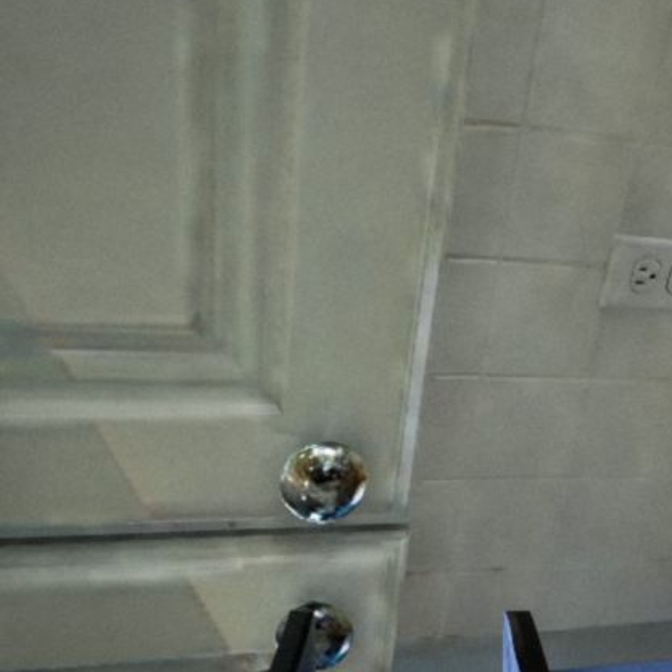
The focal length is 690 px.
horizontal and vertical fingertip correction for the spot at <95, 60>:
Left by 9.5 centimetres; up by 16.4 centimetres
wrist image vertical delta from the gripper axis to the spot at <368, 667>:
Down by 9.0 centimetres
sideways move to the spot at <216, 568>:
Left by 8.1 centimetres
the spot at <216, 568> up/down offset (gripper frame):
Down by 2.5 centimetres
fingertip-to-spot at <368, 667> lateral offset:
Left by 2.0 centimetres
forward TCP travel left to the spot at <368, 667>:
12.0 centimetres
